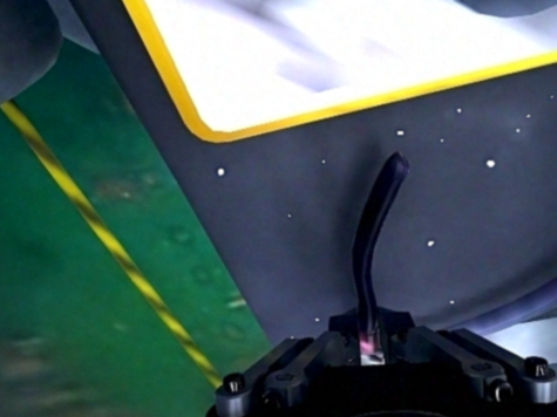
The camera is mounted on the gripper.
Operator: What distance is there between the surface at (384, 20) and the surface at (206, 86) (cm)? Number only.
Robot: 5.3
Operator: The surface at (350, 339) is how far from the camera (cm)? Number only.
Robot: 16.0
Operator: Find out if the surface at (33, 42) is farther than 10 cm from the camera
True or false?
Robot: True.
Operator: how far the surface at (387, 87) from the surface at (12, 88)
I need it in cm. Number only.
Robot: 14.1
